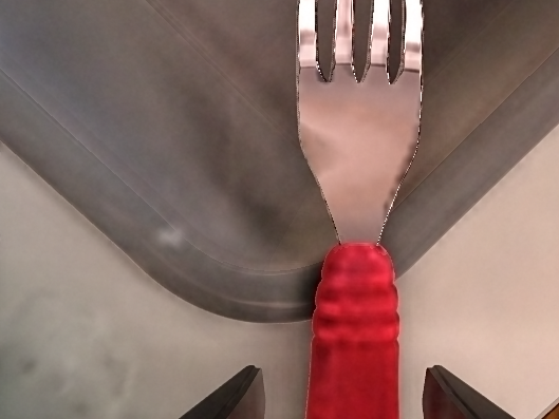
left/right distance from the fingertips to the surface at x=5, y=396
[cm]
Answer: Left 7.5 cm.
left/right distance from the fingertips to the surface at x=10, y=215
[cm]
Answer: Left 7.1 cm.
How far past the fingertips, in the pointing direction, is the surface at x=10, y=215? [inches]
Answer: 1.1 in.
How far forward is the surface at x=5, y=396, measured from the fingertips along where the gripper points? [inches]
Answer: 0.4 in.
